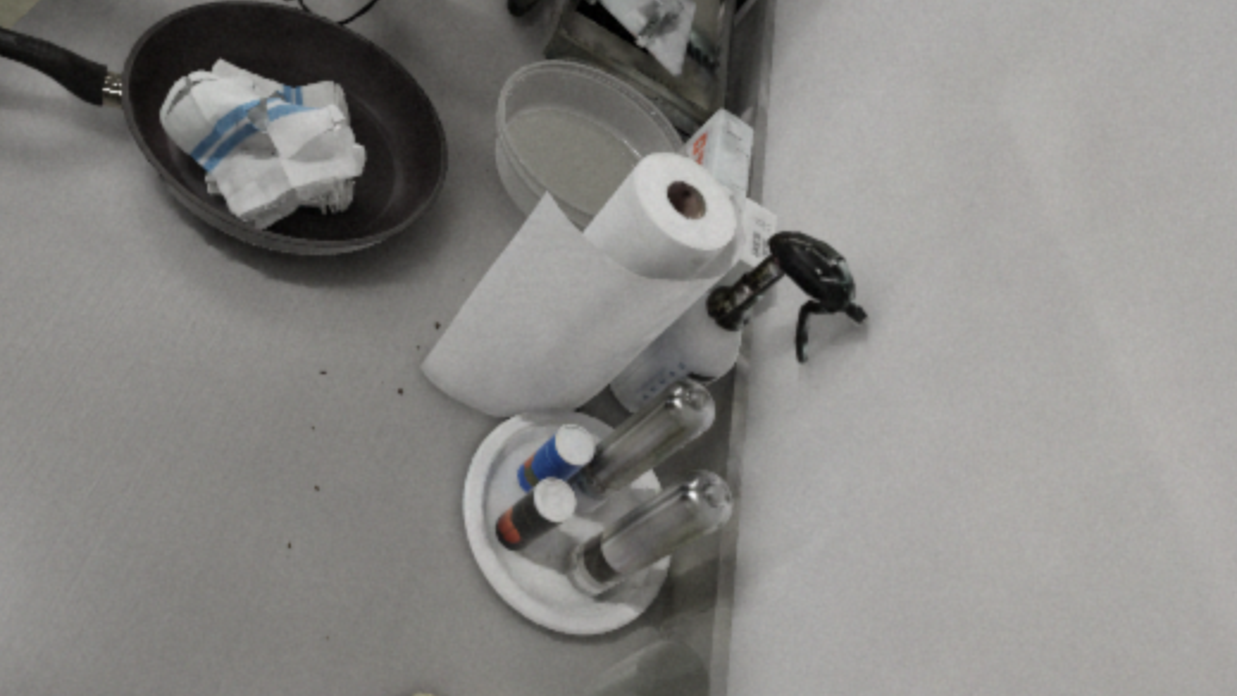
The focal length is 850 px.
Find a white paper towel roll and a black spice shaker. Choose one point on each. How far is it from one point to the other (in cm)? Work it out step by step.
White paper towel roll: pixel (585, 313), depth: about 71.9 cm
Black spice shaker: pixel (513, 530), depth: about 78.3 cm
Gap across the image: about 20.9 cm
Depth gap = 78.3 - 71.9 = 6.4 cm
Total distance = sqrt(gap across the image^2 + depth gap^2) = sqrt(20.9^2 + 6.4^2) = 21.9 cm
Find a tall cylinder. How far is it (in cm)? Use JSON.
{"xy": [670, 432], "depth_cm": 72.2}
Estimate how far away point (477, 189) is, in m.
1.01
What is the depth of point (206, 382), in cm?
74.7
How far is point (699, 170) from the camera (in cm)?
77.8
